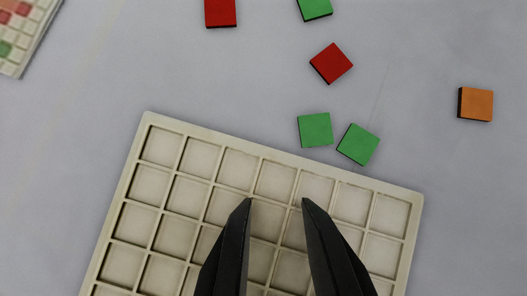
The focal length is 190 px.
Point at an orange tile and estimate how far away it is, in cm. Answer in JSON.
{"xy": [478, 101], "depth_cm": 14.5}
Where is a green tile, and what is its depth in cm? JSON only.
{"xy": [319, 131], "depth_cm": 14.1}
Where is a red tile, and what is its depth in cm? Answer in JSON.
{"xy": [326, 65], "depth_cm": 14.6}
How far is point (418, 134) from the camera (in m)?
0.146
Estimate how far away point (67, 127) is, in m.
0.143
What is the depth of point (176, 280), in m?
0.131
